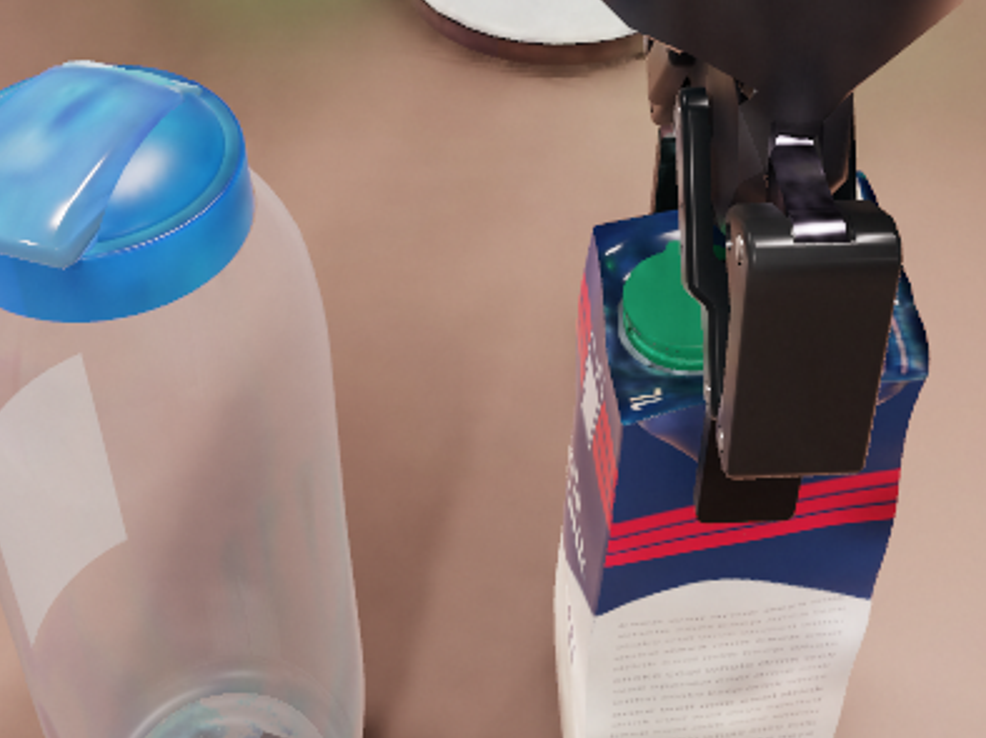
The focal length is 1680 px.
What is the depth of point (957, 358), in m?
0.648
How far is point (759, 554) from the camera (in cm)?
40.8
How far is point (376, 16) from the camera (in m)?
0.796
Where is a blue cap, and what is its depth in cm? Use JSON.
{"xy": [103, 228], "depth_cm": 31.8}
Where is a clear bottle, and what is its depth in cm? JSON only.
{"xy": [116, 464], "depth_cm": 33.8}
